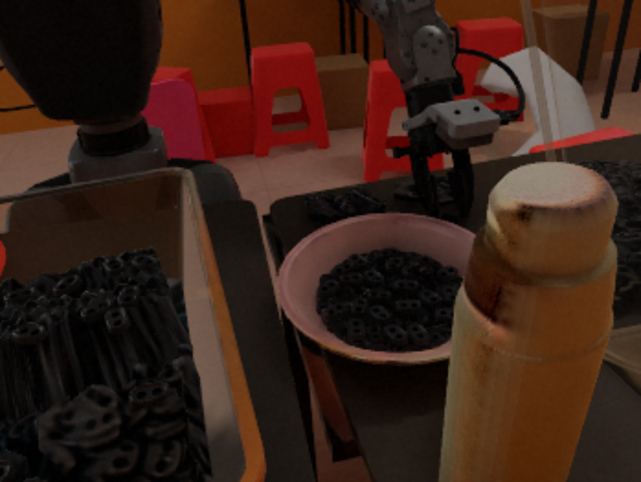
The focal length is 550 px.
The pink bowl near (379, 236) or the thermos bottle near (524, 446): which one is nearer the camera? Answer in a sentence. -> Weighing the pink bowl near (379, 236) against the thermos bottle near (524, 446) for camera distance, the nearer is the thermos bottle.
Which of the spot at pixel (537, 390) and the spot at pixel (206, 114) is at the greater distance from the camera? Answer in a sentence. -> As for the spot at pixel (537, 390) and the spot at pixel (206, 114), the farther away is the spot at pixel (206, 114).
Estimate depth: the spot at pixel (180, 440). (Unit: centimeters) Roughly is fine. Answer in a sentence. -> The z-distance from the camera to the spot at pixel (180, 440) is 29 cm.
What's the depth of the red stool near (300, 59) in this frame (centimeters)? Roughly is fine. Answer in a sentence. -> The estimated depth of the red stool near (300, 59) from the camera is 230 cm.
